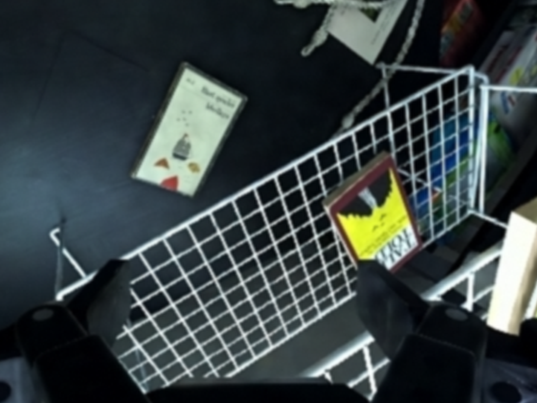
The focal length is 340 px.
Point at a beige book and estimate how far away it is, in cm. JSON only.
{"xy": [217, 107], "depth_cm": 49.7}
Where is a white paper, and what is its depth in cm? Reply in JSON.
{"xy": [360, 31], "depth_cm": 56.6}
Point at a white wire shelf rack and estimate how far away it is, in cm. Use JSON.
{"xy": [467, 69], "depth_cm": 42.5}
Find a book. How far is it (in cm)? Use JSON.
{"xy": [379, 194], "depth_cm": 41.7}
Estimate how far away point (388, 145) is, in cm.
68.8
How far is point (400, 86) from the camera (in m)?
0.646
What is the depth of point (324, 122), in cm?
60.5
